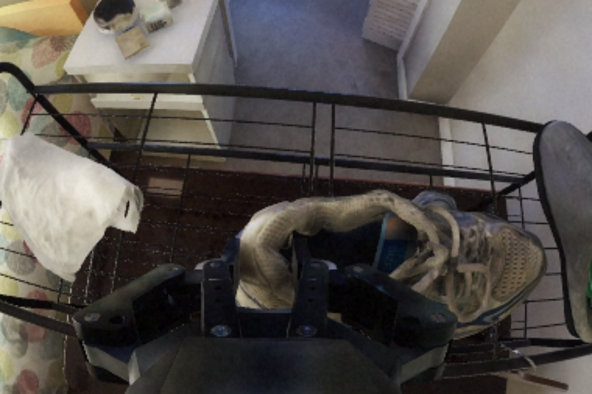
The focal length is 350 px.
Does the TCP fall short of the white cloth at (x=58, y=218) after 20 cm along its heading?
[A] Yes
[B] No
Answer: [B]
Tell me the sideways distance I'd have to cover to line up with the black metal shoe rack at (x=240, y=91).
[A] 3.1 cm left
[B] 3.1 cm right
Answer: [A]
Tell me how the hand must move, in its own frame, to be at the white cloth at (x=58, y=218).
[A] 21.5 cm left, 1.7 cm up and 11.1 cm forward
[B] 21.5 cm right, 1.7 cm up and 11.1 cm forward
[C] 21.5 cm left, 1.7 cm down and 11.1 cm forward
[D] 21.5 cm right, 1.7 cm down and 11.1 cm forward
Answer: [C]
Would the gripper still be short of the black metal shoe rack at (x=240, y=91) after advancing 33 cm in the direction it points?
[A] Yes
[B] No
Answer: [B]
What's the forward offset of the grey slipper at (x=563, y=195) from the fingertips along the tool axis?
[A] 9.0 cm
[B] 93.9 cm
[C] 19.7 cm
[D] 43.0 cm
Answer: [A]
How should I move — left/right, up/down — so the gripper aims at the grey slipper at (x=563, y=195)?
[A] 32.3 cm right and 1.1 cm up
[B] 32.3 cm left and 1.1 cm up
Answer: [A]
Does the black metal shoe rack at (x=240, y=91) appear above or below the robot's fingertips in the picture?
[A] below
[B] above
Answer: [B]
